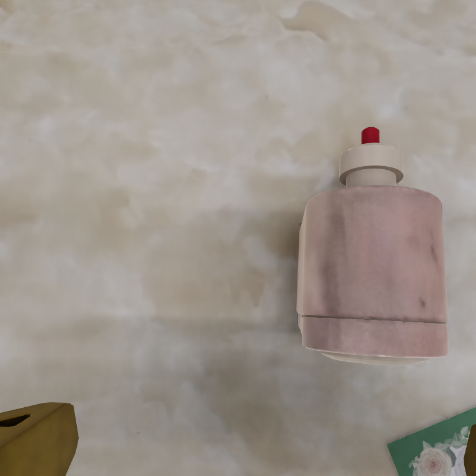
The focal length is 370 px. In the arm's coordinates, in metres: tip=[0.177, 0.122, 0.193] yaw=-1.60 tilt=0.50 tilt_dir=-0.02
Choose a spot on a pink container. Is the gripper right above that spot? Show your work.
Pink container: at (387, 264)
Where the gripper would land: (276, 361)
Offset right in the picture ≈ 0.037 m
Offset up in the picture ≈ 0.045 m
Picture right, in the arm's axes = (cos(yaw), sin(yaw)) = (cos(-1.60), sin(-1.60)) = (-0.029, -1.000)
Picture up, in the arm's axes = (-sin(yaw), cos(yaw)) = (1.000, -0.029)
Move = offset right × picture right + offset up × picture up = 0.037 × (-0.029, -1.000) + 0.045 × (1.000, -0.029) = (0.044, -0.038) m
Goal = tip + move = (0.177, 0.122) + (0.044, -0.038) = (0.221, 0.084) m
Distance to move = √(0.044² + (-0.038)²) = 0.058 m
Lined up (within 0.02 m)? 0.058 ≥ 0.02, so no
